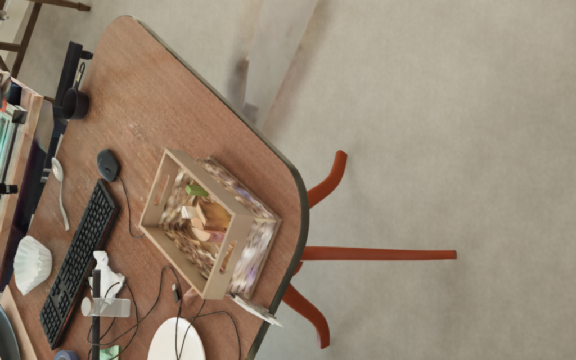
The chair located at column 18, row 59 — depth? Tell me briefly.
Estimated at 4.56 metres.

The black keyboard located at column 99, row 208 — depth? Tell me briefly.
Estimated at 2.72 metres.

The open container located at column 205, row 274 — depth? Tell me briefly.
Estimated at 2.25 metres.

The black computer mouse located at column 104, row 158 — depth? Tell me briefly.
Estimated at 2.70 metres.

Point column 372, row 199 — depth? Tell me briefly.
Estimated at 3.09 metres.

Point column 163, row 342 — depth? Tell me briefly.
Estimated at 2.43 metres.

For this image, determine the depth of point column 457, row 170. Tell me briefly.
Somewhere near 2.86 metres.

